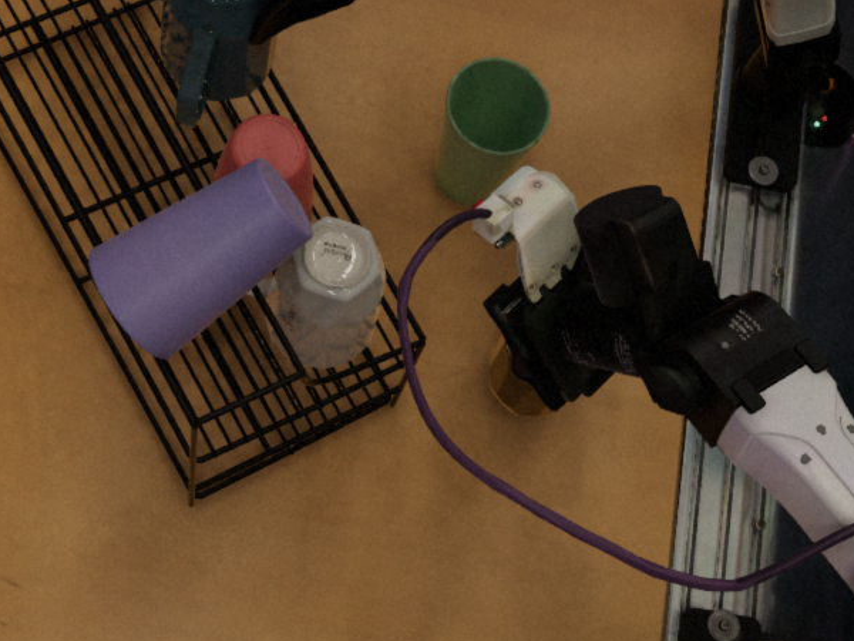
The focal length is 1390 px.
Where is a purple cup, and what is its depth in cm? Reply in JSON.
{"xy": [251, 220], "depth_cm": 87.5}
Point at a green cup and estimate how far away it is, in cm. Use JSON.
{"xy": [507, 120], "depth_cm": 121.6}
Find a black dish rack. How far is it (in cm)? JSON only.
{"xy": [372, 363], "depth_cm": 102.0}
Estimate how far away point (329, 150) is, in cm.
125.0
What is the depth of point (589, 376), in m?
0.988
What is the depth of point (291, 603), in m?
1.156
